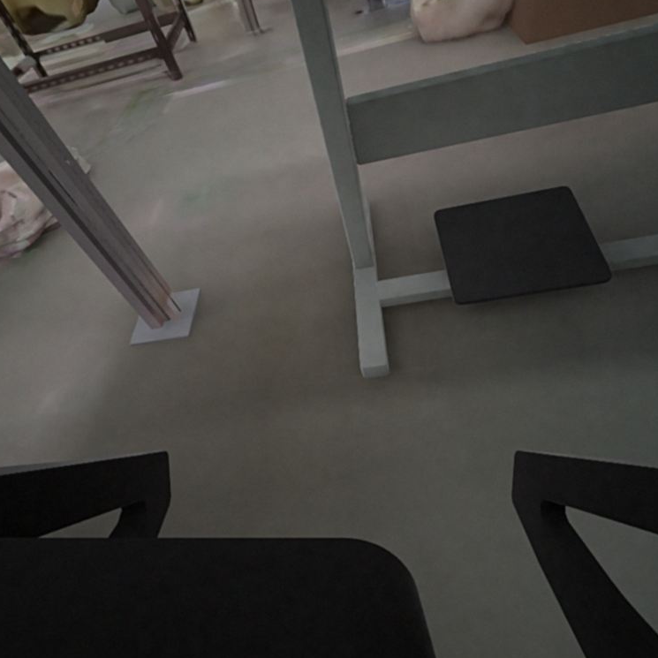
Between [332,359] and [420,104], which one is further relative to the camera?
[332,359]

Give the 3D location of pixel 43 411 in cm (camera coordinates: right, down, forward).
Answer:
(-58.4, 16.8, 87.2)

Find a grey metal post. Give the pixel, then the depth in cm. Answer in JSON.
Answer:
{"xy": [79, 216], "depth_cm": 72.8}

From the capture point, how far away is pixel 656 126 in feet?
3.281

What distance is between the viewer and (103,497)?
80mm

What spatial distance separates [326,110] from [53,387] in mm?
786

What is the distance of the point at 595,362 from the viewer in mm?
675

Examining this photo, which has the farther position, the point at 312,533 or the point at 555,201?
the point at 555,201

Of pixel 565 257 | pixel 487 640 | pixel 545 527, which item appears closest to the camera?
pixel 545 527

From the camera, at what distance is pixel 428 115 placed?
0.703 meters

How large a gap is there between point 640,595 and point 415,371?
15.69 inches

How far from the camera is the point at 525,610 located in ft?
1.655

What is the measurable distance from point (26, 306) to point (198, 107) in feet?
3.433

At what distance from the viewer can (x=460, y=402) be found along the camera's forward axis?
68.4 centimetres

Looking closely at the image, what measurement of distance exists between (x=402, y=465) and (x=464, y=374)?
189 millimetres

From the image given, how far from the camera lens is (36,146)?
24.82 inches

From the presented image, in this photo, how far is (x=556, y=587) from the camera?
0.090 m

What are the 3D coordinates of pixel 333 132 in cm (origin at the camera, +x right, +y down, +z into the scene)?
(0.7, -30.0, 65.3)
